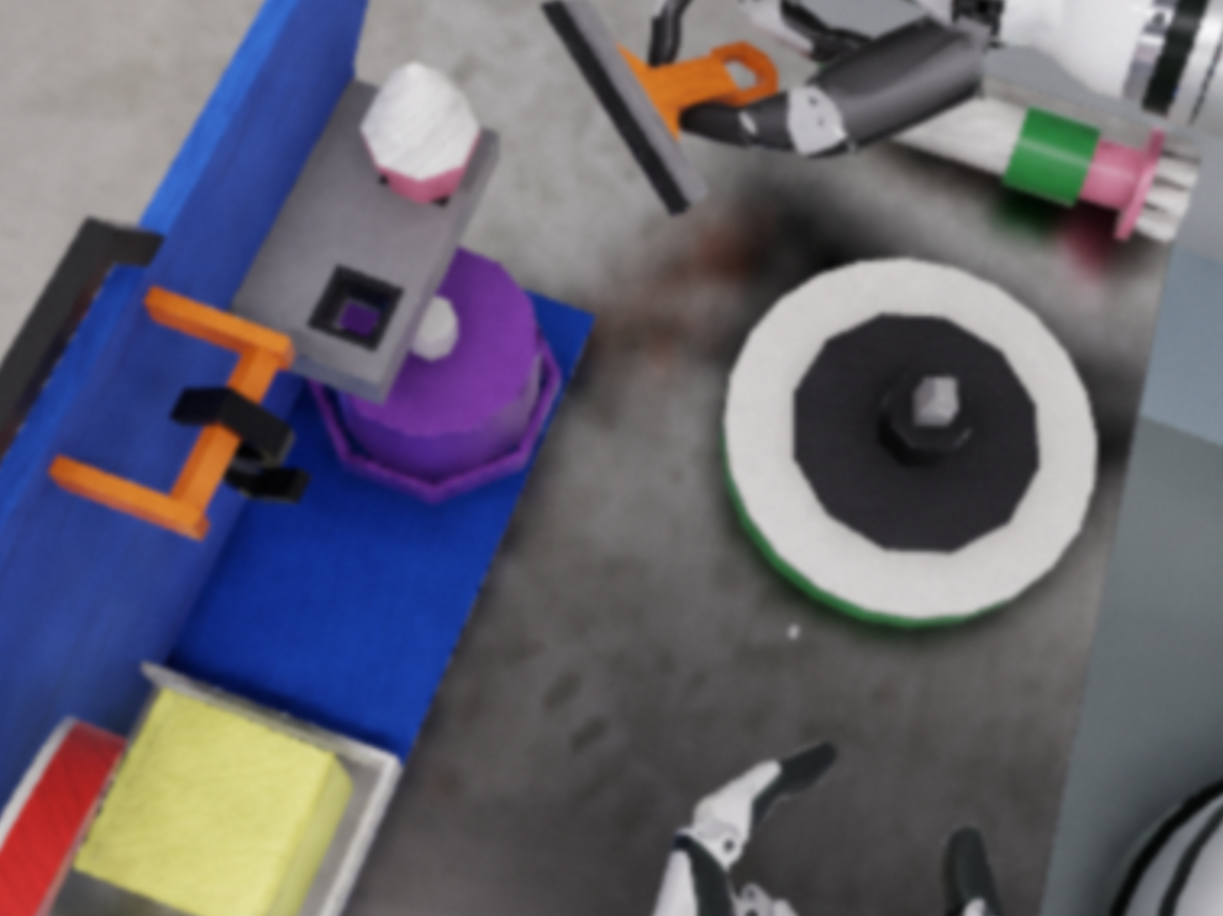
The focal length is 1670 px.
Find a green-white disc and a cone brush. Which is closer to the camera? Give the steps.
Green-white disc: at (776, 482), depth ≈ 60.6 cm
Cone brush: at (417, 140), depth ≈ 47.9 cm
Comparison: 47.9 < 60.6
Closer: cone brush
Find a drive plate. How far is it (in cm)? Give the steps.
Position in the image: (885, 456)
Opposite edges: (793, 433), (1038, 433)
Span in pixels = 1038 − 793 = 245 px
Actual span ≈ 9.2 cm
Distance = focal length × actual span ÷ span in pixels = 1670 × 9.2 ÷ 245 = 62.7 cm
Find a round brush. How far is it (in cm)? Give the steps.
Position in the image: (1147, 195)
Opposite edges: (1119, 238), (1159, 125)
Span in pixels = √((1159 − 1119)² + (238 − 125)²) = 120 px
Actual span ≈ 4.7 cm
Distance = focal length × actual span ÷ span in pixels = 1670 × 4.7 ÷ 120 = 65.4 cm
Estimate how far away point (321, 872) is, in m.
0.546
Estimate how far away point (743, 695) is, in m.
0.592
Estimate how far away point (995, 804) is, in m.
0.589
